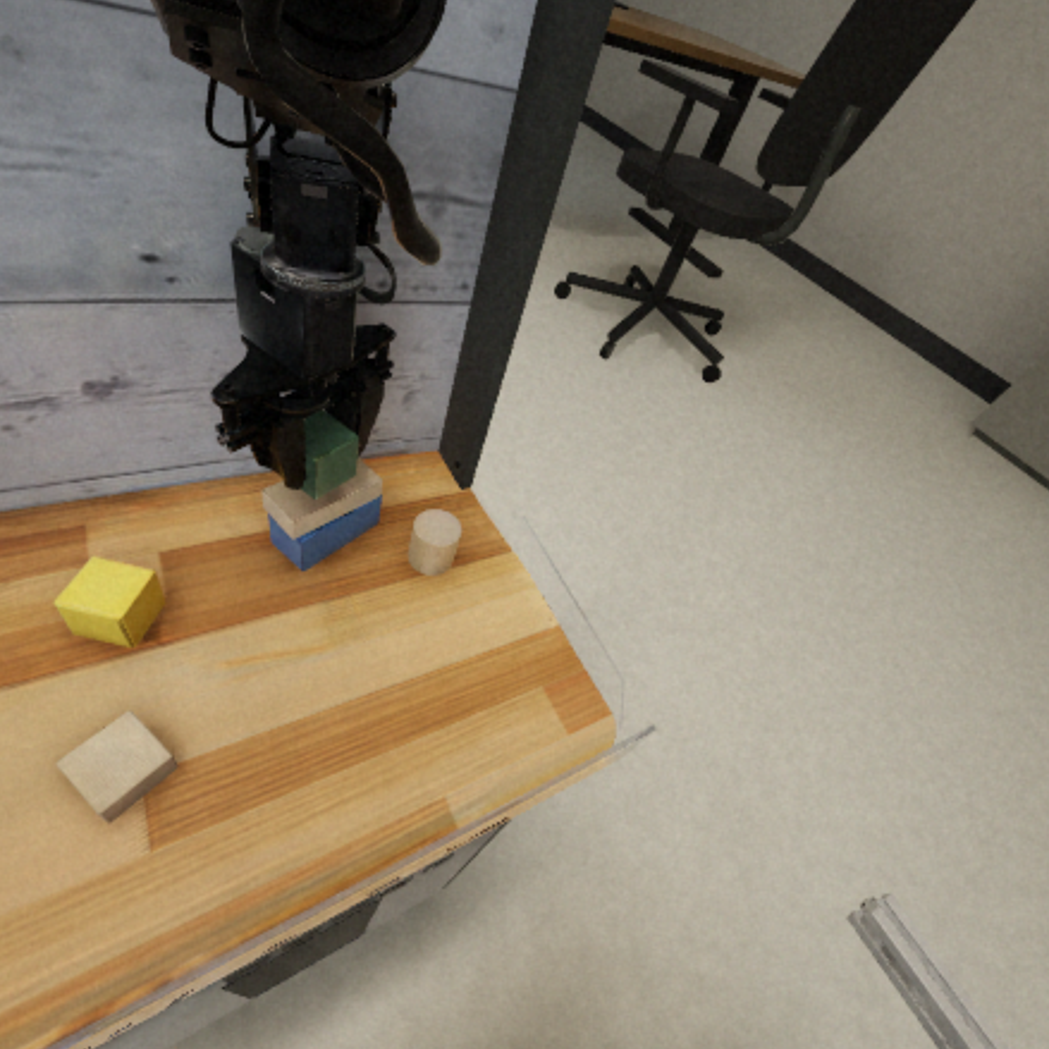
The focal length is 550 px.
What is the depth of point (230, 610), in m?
0.299
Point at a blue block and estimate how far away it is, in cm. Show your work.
Location: (297, 550)
Edges: (274, 544), (374, 527)
Apparent size = √((374 − 274)² + (544 − 527)²) = 101 px
Physical size ≈ 6.1 cm
Distance from the camera = focal length × physical size ÷ apparent size = 550 × 6.1 ÷ 101 = 33.2 cm
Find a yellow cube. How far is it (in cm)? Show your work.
Location: (91, 612)
Edges: (101, 640), (119, 561)
Apparent size = √((119 − 101)² + (640 − 561)²) = 81 px
Physical size ≈ 3.9 cm
Distance from the camera = focal length × physical size ÷ apparent size = 550 × 3.9 ÷ 81 = 26.5 cm
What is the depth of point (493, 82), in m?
0.256
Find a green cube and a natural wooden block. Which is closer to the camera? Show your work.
Green cube: pixel (323, 431), depth ≈ 28.7 cm
Natural wooden block: pixel (120, 758), depth ≈ 22.8 cm
Depths: 22.8 < 28.7
Answer: natural wooden block
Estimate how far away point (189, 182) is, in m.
0.234
